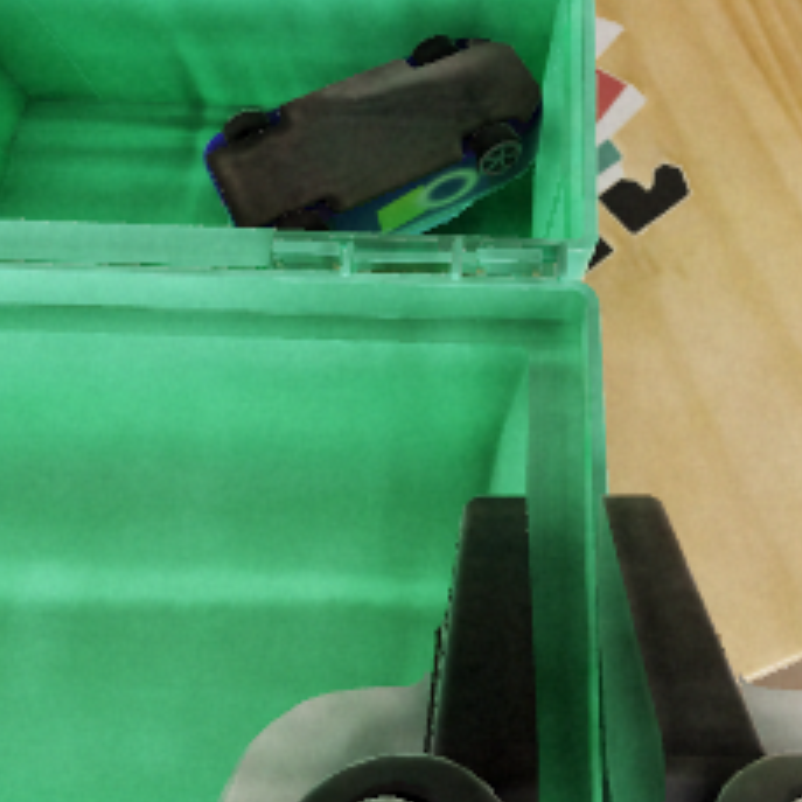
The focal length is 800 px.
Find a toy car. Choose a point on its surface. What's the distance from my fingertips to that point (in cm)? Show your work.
Where the fingertips would meet: at (565, 586), depth ≈ 8.3 cm
Toy car: at (425, 106), depth ≈ 15.9 cm
Ahead = object depth - fingertip depth = 15.9 - 8.3 = 7.6 cm
Right of the fingertips ≈ -2.4 cm
Down from the fingertips ≈ -7.1 cm
Distance = √(ahead² + right² + down²) = √(7.6² + (-2.4)² + (-7.1)²) = 10.7 cm
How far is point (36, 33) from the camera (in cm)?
17.4
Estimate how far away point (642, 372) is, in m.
0.174
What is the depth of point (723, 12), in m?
0.214
